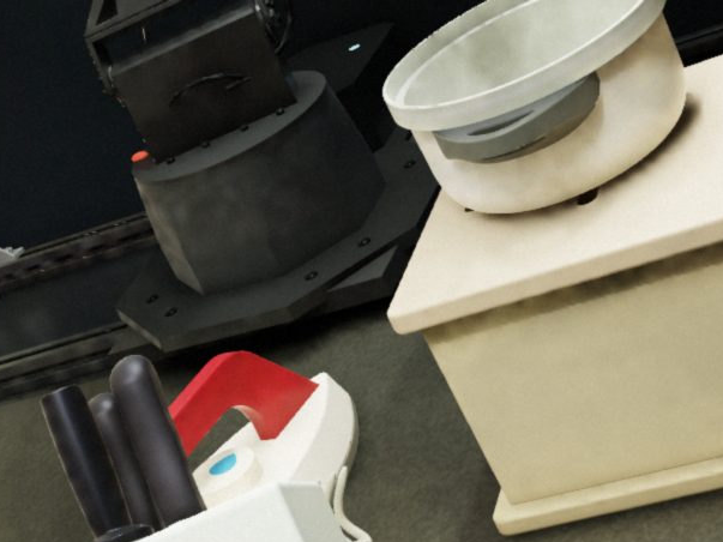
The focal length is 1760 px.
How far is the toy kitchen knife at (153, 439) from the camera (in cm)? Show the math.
Real span ≈ 1.5 cm
Edges: (134, 447), (177, 430)
Apparent span = √((177 - 134)² + (447 - 430)²) = 46 px
Depth = focal length · real span / apparent span = 1760 · 1.5 / 46 = 57.4 cm
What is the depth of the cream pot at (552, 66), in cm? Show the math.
Real span ≈ 10.6 cm
Edges: (411, 130), (681, 60)
Apparent span = √((681 - 411)² + (130 - 60)²) = 279 px
Depth = focal length · real span / apparent span = 1760 · 10.6 / 279 = 66.9 cm
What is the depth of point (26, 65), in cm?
120.9
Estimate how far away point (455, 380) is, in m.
0.68
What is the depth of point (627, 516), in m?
0.68
